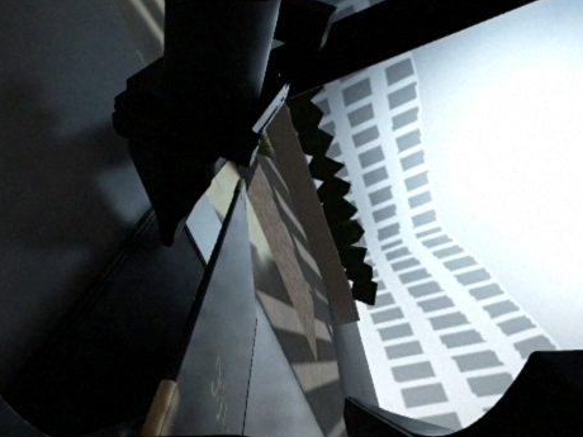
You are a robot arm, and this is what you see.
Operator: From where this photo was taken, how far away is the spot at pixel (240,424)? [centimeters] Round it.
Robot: 24
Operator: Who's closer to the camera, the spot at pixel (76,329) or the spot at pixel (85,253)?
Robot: spot at pixel (76,329)
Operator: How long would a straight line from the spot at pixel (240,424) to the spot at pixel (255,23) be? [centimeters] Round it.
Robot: 23
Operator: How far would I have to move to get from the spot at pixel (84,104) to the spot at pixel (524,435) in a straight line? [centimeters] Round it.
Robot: 25
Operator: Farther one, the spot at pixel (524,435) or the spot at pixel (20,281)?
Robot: spot at pixel (20,281)
